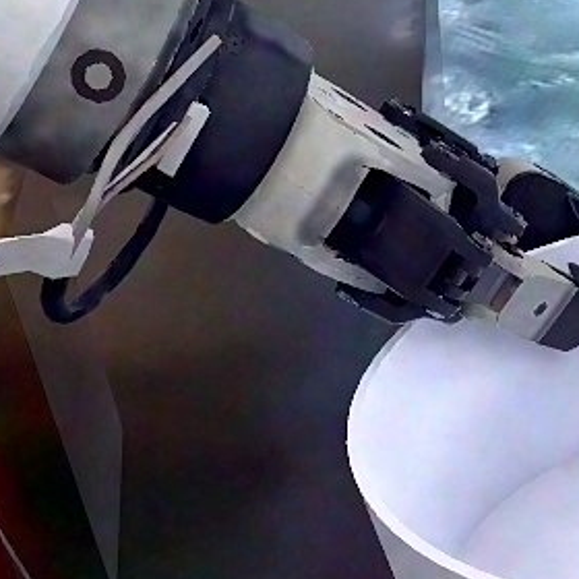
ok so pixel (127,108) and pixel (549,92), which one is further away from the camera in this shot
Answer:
pixel (549,92)
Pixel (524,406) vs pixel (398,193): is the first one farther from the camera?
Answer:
yes
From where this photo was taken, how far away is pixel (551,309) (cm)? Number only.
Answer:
33.0
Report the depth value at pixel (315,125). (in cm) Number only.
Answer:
28.0
